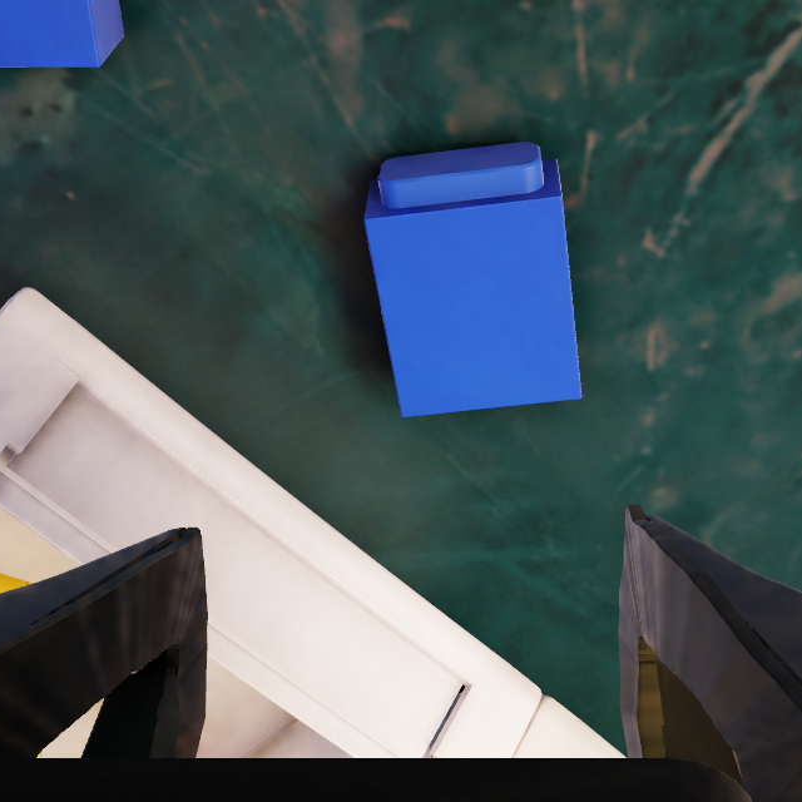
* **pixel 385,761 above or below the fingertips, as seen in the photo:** Below.
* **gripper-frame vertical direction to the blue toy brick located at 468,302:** Up.
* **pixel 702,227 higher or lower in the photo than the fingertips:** Higher.
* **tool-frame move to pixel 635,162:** Right by 3 cm, up by 3 cm, forward by 8 cm.
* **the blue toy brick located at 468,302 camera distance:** 21 cm.
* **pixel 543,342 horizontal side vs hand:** Right.
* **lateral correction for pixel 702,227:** Right.
